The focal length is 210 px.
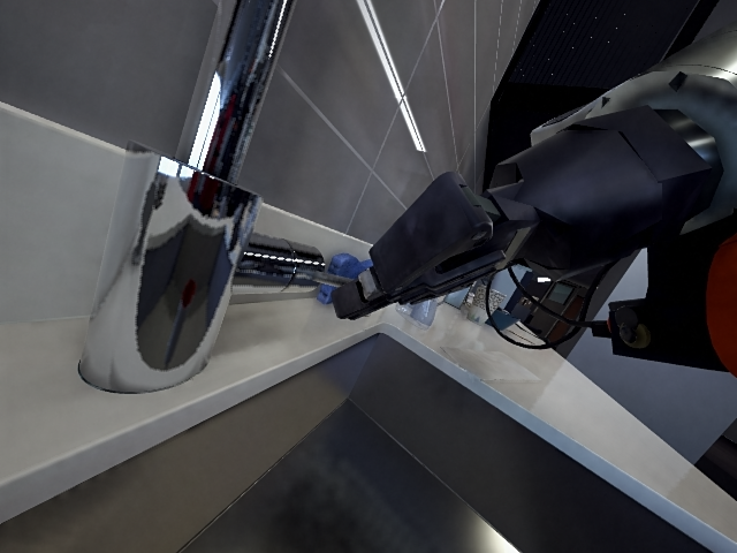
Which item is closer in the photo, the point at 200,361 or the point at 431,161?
the point at 200,361

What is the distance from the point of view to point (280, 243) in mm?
151

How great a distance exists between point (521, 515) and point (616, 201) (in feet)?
1.30

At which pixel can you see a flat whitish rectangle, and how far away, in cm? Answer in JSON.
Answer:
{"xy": [508, 368], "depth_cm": 39.7}

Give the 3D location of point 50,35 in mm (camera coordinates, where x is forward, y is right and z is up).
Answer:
(92, -138, 105)

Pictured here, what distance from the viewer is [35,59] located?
0.09 m

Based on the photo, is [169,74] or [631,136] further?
[169,74]

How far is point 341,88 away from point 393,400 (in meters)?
0.42

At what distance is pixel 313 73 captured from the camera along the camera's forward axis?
0.615ft

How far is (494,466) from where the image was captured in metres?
0.29

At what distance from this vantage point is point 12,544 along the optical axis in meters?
0.08

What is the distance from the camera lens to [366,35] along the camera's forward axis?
0.695ft

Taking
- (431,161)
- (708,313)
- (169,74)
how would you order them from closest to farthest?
1. (708,313)
2. (169,74)
3. (431,161)

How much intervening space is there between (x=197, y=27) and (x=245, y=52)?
7.6 centimetres

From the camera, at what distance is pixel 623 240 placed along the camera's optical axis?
0.09 metres

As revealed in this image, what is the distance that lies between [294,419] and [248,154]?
0.27 m

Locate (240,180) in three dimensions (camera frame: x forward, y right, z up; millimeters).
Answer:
(178, -107, 80)

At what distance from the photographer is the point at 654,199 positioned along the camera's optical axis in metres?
0.08

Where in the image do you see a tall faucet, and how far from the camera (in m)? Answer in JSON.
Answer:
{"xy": [234, 44], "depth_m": 0.088}
